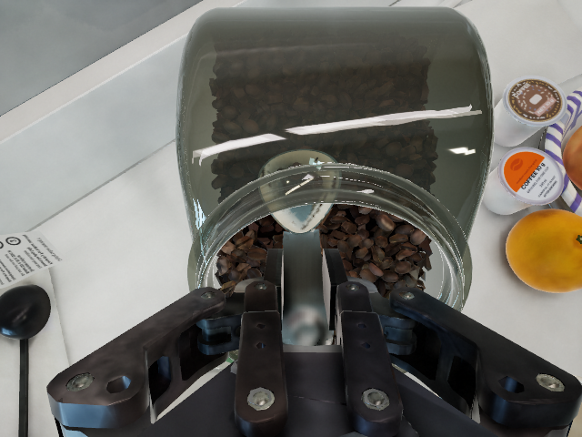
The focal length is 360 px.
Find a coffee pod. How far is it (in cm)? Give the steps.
Pixel: (516, 188)
Edges: (512, 149), (527, 207)
Apparent size = √((527 − 512)² + (207 − 149)²) = 60 px
Actual size ≈ 4.8 cm
Distance = focal length × actual size ÷ apparent size = 360 × 4.8 ÷ 60 = 28.8 cm
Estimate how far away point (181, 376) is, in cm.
11.8
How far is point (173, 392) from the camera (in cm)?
11.5
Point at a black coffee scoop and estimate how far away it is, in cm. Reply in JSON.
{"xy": [25, 313], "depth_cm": 29.2}
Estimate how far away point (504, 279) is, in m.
0.304
